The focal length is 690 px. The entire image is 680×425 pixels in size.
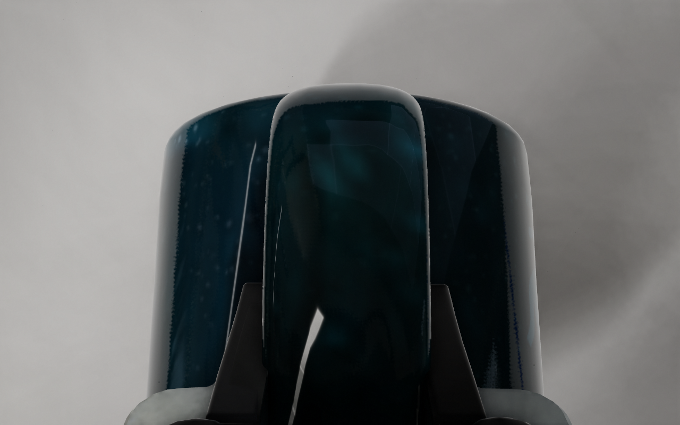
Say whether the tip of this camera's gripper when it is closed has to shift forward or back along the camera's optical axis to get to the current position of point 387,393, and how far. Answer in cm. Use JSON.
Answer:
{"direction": "back", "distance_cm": 3.1}

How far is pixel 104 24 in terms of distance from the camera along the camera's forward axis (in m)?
0.246

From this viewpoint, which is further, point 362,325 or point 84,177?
point 84,177

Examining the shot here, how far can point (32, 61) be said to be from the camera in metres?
0.248

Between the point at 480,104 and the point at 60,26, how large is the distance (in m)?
0.153

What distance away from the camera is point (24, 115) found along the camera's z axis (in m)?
0.251

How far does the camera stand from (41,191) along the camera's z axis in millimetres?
255

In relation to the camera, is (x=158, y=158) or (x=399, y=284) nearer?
(x=399, y=284)

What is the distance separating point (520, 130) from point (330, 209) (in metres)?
0.166

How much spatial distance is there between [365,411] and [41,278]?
0.202 metres

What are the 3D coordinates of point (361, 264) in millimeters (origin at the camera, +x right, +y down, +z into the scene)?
(3, 7, 97)

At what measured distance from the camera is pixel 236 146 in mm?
143

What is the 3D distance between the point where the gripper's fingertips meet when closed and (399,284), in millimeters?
32

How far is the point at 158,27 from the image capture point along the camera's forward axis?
24.6 centimetres

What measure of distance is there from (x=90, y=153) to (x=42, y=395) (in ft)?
0.319

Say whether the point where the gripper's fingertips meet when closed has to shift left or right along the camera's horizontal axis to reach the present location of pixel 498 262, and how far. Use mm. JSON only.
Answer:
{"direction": "right", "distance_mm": 32}

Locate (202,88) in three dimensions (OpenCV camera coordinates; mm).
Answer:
(-50, -45, 249)

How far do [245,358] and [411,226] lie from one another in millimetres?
31

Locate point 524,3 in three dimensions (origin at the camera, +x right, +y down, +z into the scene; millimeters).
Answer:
(65, -74, 242)

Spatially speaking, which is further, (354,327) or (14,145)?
(14,145)

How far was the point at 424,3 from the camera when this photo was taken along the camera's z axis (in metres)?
0.243

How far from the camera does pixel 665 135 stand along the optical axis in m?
0.248

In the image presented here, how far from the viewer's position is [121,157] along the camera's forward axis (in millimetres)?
253

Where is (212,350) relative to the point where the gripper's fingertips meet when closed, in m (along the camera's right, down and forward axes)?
(-0.026, 0.006, 0.010)

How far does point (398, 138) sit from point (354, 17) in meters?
0.151
